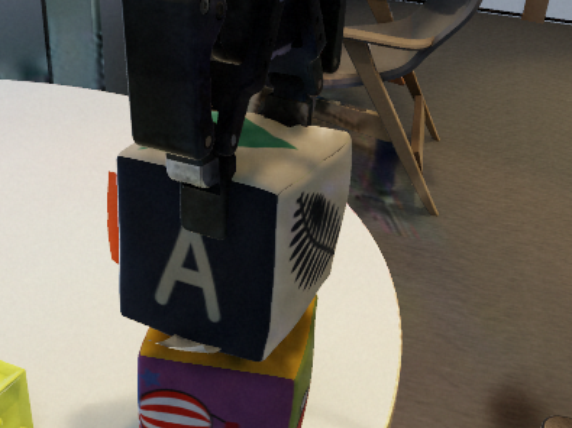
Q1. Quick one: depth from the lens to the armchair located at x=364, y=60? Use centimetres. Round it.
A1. 224

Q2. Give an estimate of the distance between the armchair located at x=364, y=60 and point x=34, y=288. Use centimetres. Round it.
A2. 174

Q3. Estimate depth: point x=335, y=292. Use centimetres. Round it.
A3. 67

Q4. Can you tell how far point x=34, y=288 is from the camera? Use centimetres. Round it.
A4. 65

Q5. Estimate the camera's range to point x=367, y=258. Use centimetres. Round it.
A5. 73

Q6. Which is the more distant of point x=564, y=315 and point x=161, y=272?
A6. point x=564, y=315

